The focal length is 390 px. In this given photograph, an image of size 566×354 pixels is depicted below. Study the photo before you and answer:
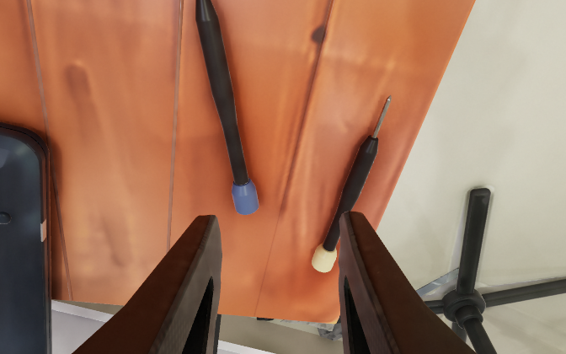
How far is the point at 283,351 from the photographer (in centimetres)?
94.0

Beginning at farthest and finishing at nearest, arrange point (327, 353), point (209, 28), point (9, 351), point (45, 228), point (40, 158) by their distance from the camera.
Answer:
point (327, 353)
point (9, 351)
point (45, 228)
point (40, 158)
point (209, 28)

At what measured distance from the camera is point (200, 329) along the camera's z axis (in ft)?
0.28

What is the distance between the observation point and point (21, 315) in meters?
0.23

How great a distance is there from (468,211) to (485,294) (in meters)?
0.26

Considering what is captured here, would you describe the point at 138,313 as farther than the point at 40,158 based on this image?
No

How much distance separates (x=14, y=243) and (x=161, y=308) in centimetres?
17.9

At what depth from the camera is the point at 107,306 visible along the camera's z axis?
834 millimetres

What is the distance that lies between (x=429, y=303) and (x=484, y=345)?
140 mm

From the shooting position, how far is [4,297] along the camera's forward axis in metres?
0.22

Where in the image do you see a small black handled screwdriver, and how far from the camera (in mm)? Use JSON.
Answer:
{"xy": [219, 77], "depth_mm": 164}

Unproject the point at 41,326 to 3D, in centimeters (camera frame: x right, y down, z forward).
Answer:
(-15.0, 9.3, 24.6)

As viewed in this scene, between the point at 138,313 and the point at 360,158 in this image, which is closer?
the point at 138,313

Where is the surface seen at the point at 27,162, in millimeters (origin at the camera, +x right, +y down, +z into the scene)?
(-115, -7, 178)

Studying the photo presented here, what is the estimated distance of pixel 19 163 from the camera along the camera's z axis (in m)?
0.18

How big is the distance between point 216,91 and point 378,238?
109 millimetres

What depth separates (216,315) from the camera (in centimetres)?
9.5

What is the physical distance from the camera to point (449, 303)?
0.89 meters
